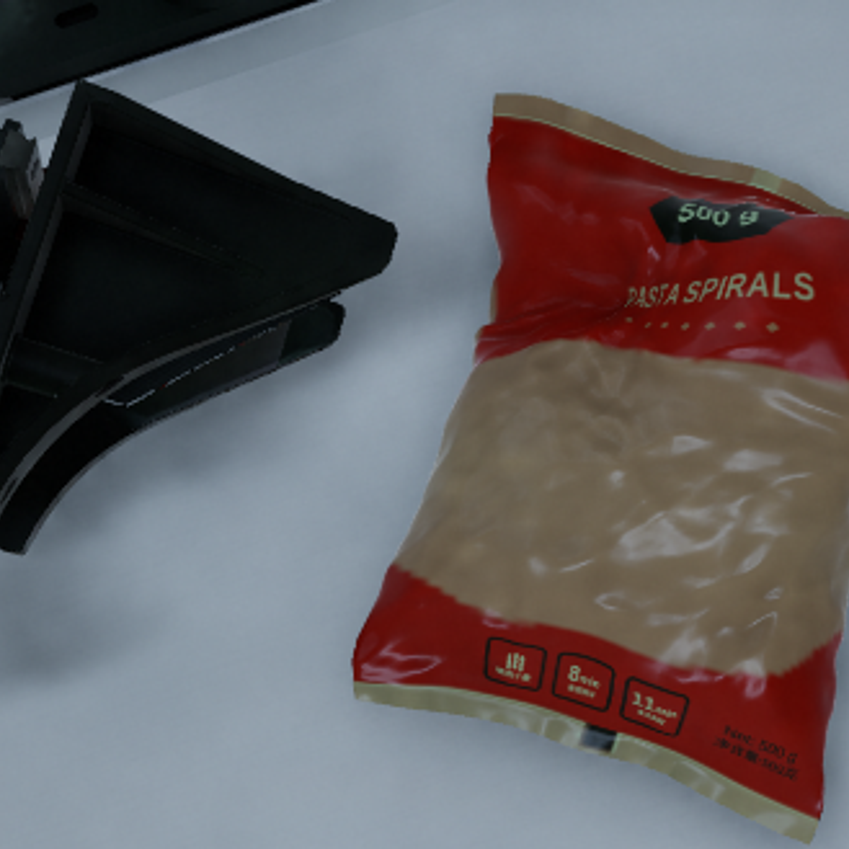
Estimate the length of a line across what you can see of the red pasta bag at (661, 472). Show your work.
Actual size ~ 20.2 cm
Edge pixels: (584, 750), (748, 165)
Size in pixels = sqrt((748 - 584)**2 + (750 - 165)**2) = 608 px
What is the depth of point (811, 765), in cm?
43.3
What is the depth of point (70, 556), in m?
0.486
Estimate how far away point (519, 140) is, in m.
0.470
